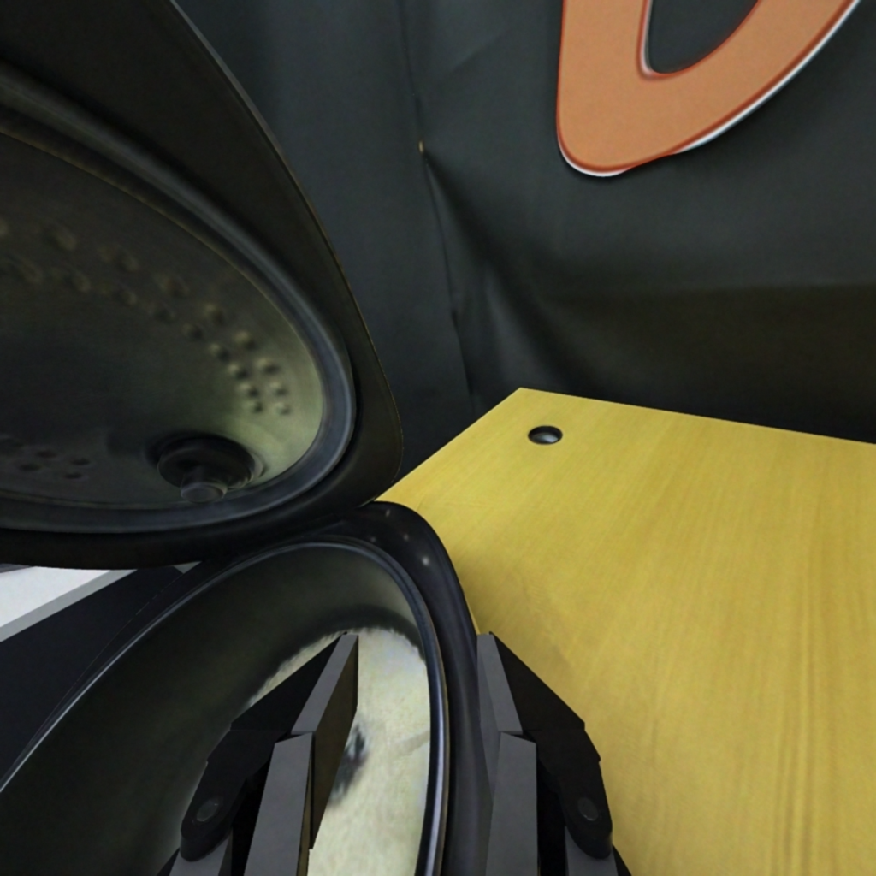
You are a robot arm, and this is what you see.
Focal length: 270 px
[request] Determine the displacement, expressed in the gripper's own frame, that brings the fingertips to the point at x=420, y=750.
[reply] 0.3 centimeters to the left; 9.9 centimeters down; 6.8 centimeters forward
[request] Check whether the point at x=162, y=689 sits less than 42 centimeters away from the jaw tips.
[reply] yes
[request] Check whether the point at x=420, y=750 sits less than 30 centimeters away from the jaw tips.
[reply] yes
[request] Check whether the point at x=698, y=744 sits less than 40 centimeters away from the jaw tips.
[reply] yes
